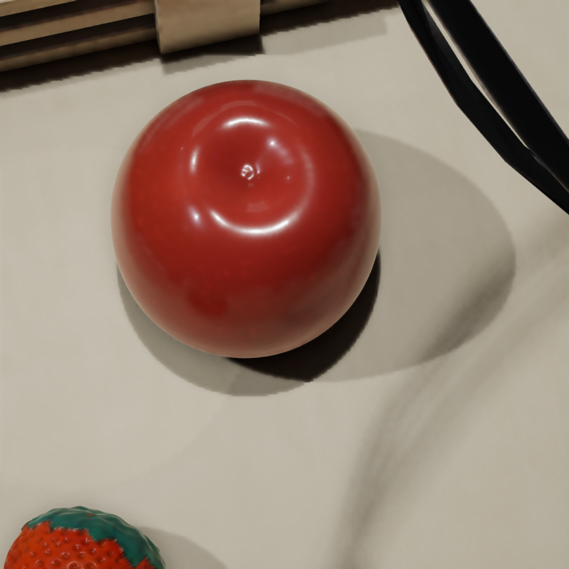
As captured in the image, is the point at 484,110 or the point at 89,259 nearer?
the point at 484,110

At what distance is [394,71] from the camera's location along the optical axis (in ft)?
2.091

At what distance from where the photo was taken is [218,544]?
59.6cm

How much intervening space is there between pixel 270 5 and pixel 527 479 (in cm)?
16.0

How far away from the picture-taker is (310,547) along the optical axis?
0.596 m

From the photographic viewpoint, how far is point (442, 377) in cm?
61.1

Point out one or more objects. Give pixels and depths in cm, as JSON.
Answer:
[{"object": "big red fruit", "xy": [203, 224], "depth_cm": 55.4}]

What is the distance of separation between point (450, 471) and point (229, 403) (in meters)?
0.066

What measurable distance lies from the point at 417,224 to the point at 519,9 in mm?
76

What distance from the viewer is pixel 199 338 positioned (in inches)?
22.80

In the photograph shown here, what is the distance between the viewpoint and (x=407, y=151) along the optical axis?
63.0 cm

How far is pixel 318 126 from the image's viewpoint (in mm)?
565

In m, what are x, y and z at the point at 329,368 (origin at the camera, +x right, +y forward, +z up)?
(0.013, 0.611, -0.024)

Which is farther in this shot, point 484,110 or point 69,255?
point 69,255

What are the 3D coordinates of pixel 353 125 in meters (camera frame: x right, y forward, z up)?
(0.021, 0.632, 0.047)

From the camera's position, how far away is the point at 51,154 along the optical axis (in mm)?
627

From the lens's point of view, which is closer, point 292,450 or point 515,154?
point 515,154

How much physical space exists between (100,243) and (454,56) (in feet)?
0.932
